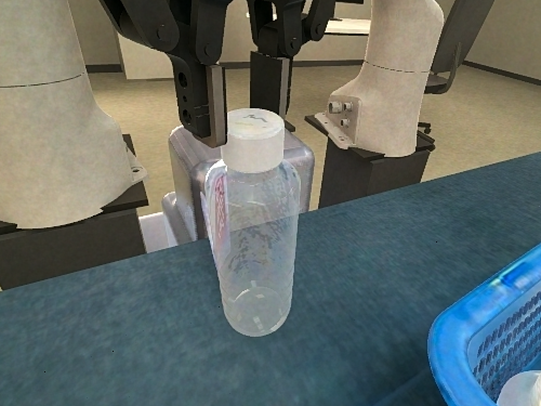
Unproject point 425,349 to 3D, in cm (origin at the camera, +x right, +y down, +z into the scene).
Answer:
(12.9, 12.0, 25.3)

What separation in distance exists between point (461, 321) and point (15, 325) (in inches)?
12.42

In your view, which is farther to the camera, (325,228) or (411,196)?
(411,196)

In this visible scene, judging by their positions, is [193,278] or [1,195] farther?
[1,195]

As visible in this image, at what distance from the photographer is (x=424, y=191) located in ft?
1.483

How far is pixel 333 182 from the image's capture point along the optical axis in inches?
25.45

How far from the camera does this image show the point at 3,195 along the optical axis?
0.352 m

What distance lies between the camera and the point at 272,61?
6.25 inches

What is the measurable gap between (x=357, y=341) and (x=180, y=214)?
1.419ft

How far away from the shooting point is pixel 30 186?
347mm

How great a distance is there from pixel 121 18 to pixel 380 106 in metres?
0.462

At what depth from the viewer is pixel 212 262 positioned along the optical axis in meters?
0.330

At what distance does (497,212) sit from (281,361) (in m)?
0.364

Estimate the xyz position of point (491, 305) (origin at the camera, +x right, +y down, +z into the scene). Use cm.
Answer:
(12.0, 5.6, 16.2)

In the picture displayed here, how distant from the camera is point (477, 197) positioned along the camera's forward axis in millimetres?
442

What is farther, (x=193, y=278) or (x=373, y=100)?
(x=373, y=100)

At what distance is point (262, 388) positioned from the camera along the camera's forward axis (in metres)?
0.232

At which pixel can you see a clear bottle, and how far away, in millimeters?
(259, 235), 176 millimeters
